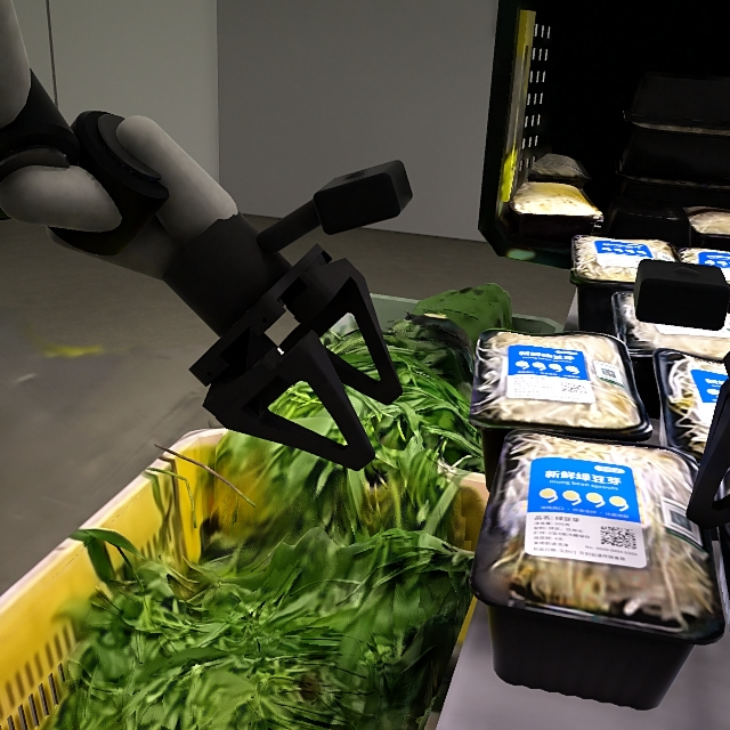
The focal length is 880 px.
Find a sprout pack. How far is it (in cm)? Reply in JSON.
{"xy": [592, 534], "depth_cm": 45.8}
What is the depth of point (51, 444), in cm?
216.0
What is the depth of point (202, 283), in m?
0.459
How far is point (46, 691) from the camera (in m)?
0.839
